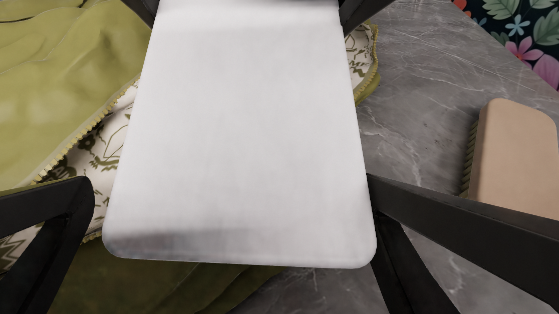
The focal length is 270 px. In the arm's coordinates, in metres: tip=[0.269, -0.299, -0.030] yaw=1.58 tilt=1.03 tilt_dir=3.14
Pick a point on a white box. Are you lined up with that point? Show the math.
White box: at (236, 124)
Where the gripper would land, going straight down: (225, 218)
Error right in the image: about 0.004 m
Error up in the image: about 0.019 m
Image right, in the arm's axes = (cos(yaw), sin(yaw)) = (cos(1.58), sin(1.58)) = (-0.009, 1.000)
Image up, in the arm's axes = (-sin(yaw), cos(yaw)) = (-1.000, -0.009)
Move = error right * image right + error up * image up = 0.004 * (-0.009, 1.000) + 0.019 * (-1.000, -0.009) = (-0.019, 0.004) m
Goal = tip + move = (0.269, -0.299) + (-0.019, 0.004) = (0.250, -0.295) m
Length of the move = sqrt((-0.019)^2 + 0.004^2) = 0.019 m
Lined up (within 0.02 m)? 0.019 < 0.02, so yes
